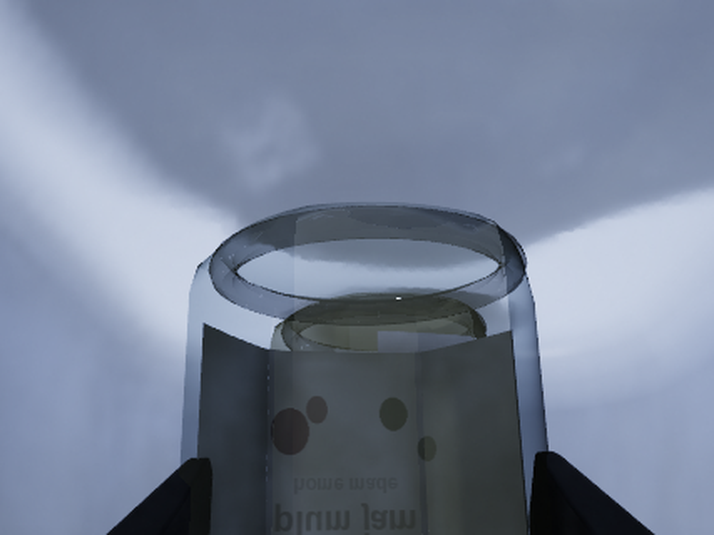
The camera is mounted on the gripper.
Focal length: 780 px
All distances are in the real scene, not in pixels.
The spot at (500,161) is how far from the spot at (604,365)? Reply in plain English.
A string stretched from the spot at (604,365) to the spot at (500,161) would measure 9.7 centimetres.
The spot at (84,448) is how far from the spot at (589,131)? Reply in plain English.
A string stretched from the spot at (589,131) to the spot at (84,448) would measure 12.2 centimetres.
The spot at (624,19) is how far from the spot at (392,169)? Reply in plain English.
A string stretched from the spot at (392,169) to the spot at (624,19) would measure 4.0 centimetres.
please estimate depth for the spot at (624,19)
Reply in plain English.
Along the camera's viewing axis, the spot at (624,19) is 8.2 centimetres out.
